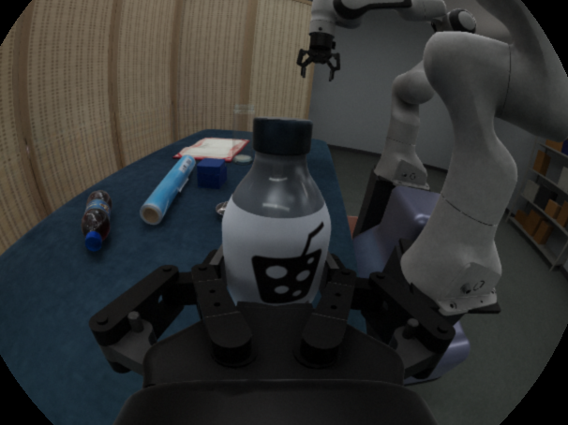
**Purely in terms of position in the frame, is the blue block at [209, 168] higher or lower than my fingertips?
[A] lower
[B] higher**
B

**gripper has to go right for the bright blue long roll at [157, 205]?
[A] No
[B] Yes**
A

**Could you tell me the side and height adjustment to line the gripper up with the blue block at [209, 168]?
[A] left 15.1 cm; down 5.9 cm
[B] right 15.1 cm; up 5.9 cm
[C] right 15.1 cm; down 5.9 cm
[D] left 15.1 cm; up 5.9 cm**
D

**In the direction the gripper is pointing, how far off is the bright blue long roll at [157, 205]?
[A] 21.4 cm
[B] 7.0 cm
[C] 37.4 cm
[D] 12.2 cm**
A

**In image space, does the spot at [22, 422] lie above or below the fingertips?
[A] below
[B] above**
A

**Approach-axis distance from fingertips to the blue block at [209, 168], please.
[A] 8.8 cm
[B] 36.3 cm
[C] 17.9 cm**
B

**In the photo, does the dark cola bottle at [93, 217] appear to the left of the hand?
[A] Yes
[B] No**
A

